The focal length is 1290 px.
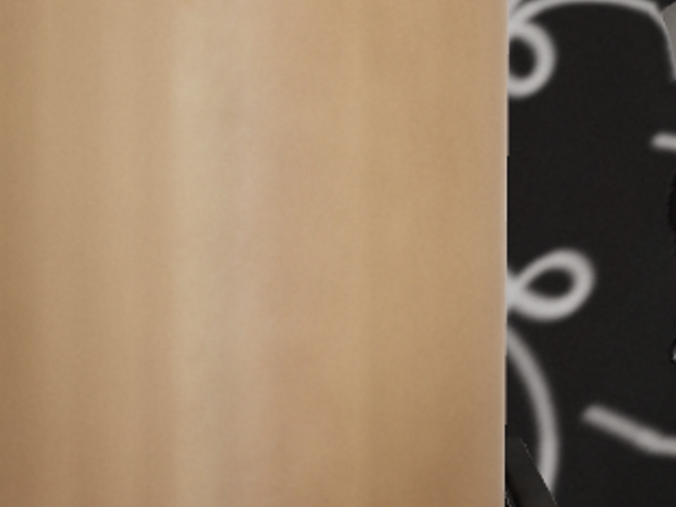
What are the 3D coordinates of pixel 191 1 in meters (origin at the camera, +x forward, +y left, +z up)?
(0.125, 0.014, 0.025)

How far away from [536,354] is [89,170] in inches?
9.56

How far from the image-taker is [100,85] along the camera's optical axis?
0.415 feet

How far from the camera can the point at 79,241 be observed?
128 mm

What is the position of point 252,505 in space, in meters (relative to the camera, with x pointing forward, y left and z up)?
(0.128, 0.008, -0.025)

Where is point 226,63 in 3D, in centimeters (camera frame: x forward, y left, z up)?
(12.6, 1.1, 1.8)

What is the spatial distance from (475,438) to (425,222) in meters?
0.026

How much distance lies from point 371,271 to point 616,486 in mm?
259

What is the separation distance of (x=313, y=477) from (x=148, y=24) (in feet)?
0.156

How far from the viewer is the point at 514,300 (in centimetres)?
34.9

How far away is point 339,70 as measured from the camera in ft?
0.422

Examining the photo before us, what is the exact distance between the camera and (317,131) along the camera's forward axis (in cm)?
12.8

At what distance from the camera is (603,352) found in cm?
35.9

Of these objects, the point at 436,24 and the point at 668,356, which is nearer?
the point at 436,24

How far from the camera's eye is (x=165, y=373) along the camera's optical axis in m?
0.126

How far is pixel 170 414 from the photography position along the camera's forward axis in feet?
0.415

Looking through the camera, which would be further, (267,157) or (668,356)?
(668,356)

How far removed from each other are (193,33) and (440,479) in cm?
5.3

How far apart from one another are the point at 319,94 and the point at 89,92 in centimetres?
2.3

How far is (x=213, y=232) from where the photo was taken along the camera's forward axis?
0.126 metres
